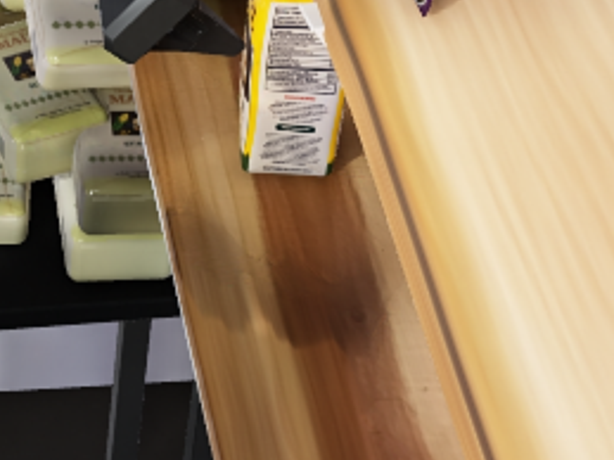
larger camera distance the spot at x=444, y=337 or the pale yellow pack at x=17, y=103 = the pale yellow pack at x=17, y=103
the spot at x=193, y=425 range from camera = 225 centimeters
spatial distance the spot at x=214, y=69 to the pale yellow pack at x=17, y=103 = 32 centimeters
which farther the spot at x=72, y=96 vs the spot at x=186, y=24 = the spot at x=72, y=96
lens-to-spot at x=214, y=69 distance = 179 centimeters
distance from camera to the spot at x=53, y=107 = 204 centimeters
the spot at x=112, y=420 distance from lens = 276 centimeters
